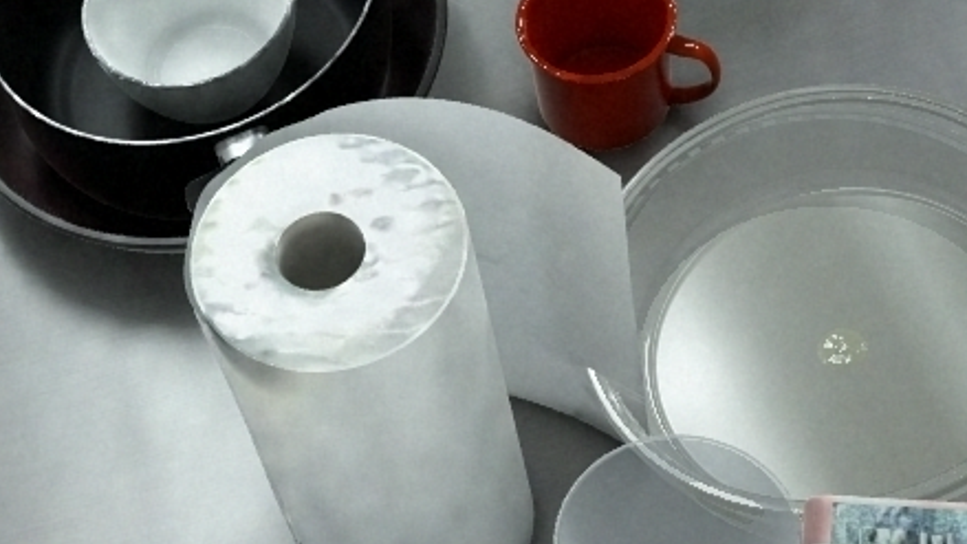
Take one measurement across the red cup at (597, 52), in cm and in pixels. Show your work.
Actual span ≈ 9.6 cm
Opposite edges: (536, 92), (675, 2)
Span in the image = √((675 − 536)² + (92 − 2)²) = 166 px
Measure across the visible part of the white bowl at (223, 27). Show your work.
Actual span ≈ 13.2 cm
Opposite edges: (82, 19), (294, 19)
Span in the image = 294 − 82 = 212 px
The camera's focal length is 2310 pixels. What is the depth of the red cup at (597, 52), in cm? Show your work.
Depth = focal length × actual span / span in the image = 2310 × 9.6 / 166 = 133.6 cm
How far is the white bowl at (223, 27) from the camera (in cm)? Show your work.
Depth = focal length × actual span / span in the image = 2310 × 13.2 / 212 = 143.8 cm
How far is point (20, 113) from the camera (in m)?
1.354
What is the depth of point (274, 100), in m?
1.429
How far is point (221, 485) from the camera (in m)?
1.296
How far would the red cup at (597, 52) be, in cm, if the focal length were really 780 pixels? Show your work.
Depth = focal length × actual span / span in the image = 780 × 9.6 / 166 = 45.1 cm
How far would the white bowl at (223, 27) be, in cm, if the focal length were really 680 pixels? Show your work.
Depth = focal length × actual span / span in the image = 680 × 13.2 / 212 = 42.3 cm
